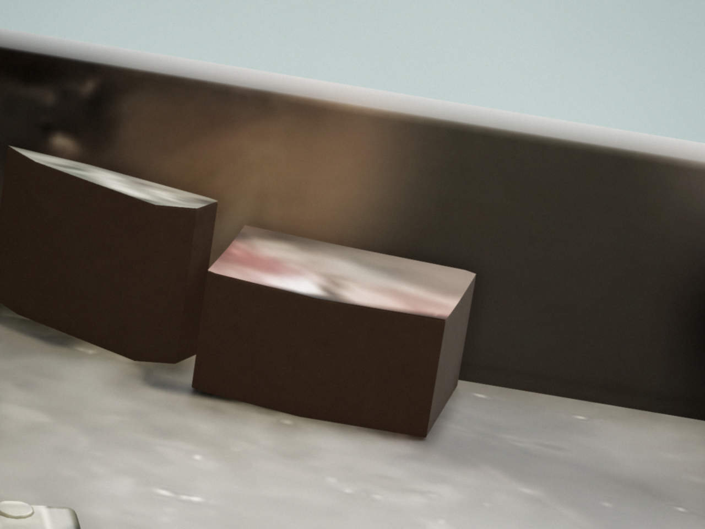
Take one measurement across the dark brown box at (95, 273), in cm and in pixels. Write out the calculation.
True size ≈ 3.7 cm
Opposite edges: (80, 339), (120, 173)
Size in the image = sqrt((120 - 80)^2 + (339 - 173)^2) = 171 px
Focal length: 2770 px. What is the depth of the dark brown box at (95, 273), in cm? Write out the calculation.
Depth = focal length * true size / size in the image = 2770 * 3.7 / 171 = 59.9 cm
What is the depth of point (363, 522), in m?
0.529
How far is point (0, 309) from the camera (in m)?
0.609
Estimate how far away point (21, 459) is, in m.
0.533
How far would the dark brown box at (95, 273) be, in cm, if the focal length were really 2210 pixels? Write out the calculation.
Depth = focal length * true size / size in the image = 2210 * 3.7 / 171 = 47.8 cm
